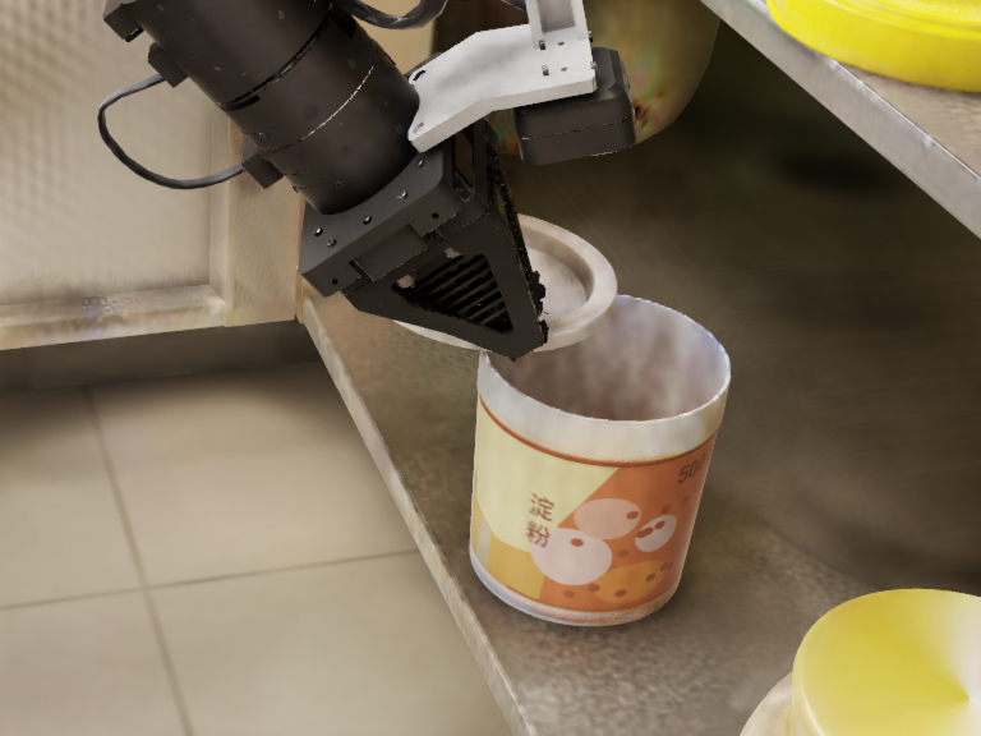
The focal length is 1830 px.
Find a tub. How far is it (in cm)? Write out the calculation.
Location: (616, 477)
Endpoints: (554, 622), (619, 293)
Apparent size = √((619 - 554)² + (622 - 293)²) = 335 px
Real size ≈ 15.6 cm
Distance = focal length × real size / apparent size = 1830 × 15.6 / 335 = 85.2 cm
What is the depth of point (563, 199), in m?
1.193
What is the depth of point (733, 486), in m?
0.934
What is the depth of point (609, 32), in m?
1.160
